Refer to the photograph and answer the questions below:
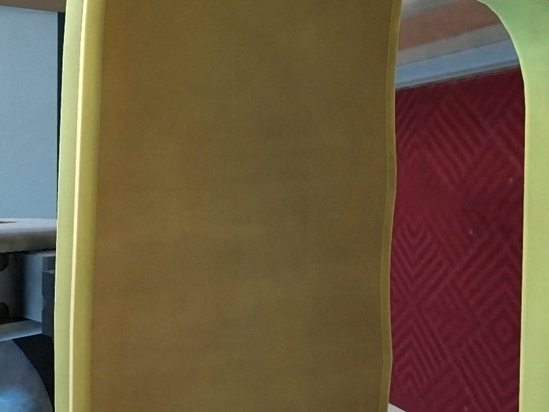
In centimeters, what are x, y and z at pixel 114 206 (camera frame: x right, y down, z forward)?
(-1.6, 0.0, 6.1)

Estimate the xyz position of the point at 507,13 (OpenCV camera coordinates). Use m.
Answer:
(0.045, -0.037, 0.125)

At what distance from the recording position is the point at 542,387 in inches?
5.21

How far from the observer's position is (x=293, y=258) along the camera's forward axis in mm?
68

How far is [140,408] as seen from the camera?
63 mm

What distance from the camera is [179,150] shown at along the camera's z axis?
0.063 m

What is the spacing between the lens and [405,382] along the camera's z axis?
123.4 cm

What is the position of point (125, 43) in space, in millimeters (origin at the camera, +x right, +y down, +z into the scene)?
(-15, -16, 61)

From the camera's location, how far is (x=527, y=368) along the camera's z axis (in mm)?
135

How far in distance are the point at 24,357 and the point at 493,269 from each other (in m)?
0.859

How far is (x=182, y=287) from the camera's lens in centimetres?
6.4

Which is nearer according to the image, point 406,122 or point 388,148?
point 388,148

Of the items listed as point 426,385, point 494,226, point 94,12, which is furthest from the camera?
point 426,385

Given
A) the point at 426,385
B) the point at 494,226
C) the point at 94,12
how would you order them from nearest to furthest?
the point at 94,12 < the point at 494,226 < the point at 426,385

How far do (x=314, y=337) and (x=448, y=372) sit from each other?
114.2cm

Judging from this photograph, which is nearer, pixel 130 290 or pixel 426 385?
pixel 130 290

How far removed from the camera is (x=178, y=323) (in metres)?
0.064

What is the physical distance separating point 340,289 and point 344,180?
0.039ft

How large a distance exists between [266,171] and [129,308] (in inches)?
0.79

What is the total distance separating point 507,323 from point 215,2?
104.8cm

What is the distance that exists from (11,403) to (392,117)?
35.5 centimetres

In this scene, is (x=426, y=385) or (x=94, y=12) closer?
(x=94, y=12)

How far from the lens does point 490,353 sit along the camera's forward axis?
105.1 cm
